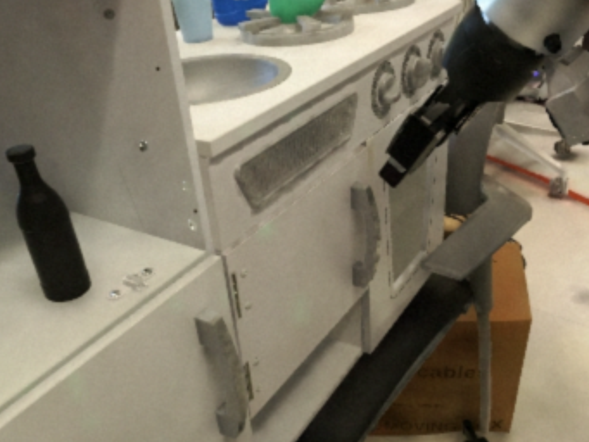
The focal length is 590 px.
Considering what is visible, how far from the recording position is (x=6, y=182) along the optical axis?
1.862 feet

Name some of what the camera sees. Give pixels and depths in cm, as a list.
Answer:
- black bottle (49,233): 37.4 cm
- sink basin (223,69): 61.6 cm
- light blue cup (199,31): 68.5 cm
- cabinet door (310,294): 58.3 cm

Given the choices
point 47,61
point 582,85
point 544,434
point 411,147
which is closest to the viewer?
point 582,85

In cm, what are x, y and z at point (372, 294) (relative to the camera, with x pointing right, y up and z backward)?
(9.5, -9.1, -72.5)

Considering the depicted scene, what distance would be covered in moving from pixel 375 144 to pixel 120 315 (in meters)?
0.361

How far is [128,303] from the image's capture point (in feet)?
1.295

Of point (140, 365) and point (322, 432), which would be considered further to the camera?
point (322, 432)

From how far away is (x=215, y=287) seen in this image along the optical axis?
17.59 inches

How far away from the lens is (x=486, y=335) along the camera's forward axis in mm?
1017

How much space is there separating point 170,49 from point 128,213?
15.7cm

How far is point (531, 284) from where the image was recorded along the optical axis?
1.688 meters

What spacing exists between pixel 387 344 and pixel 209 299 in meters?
0.455

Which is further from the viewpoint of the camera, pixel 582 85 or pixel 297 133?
pixel 297 133

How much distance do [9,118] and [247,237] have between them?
0.239 metres

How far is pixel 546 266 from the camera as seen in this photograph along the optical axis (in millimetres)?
1757

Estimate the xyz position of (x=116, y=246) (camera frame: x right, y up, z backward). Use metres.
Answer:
(-0.142, -0.020, -0.465)

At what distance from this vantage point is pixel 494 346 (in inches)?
44.36

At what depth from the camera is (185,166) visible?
0.416m
